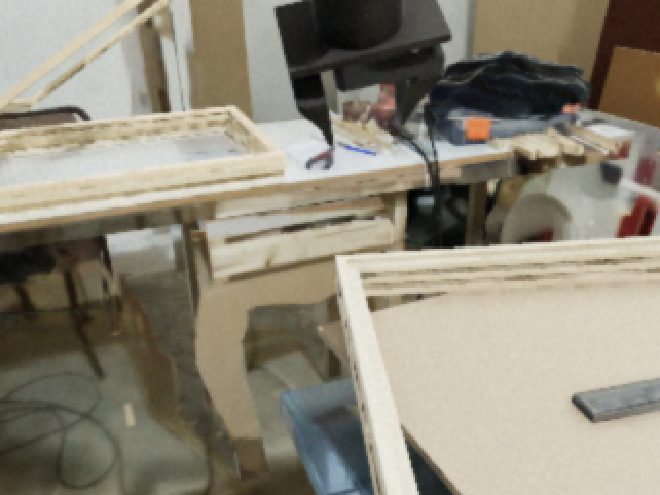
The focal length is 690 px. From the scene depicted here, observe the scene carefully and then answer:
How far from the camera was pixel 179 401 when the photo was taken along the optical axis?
207.2cm

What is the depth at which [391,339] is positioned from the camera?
688 mm

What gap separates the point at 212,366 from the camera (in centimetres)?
153.6

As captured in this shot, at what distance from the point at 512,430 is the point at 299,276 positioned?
1.03m

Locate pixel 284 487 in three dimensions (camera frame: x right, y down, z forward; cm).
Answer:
(-12.2, 63.0, 174.5)

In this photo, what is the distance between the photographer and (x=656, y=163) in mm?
2231

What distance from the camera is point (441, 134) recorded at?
1635mm

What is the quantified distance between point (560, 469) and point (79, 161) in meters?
1.29

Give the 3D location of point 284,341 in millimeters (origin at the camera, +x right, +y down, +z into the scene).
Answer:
(-165, 335, 2372)

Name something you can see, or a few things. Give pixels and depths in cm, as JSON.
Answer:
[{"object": "black cloth", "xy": [496, 77], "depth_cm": 160.5}]

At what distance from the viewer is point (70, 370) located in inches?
87.63

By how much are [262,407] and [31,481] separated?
68.3 centimetres

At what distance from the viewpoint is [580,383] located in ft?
2.04

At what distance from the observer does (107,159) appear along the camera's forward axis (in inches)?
60.21
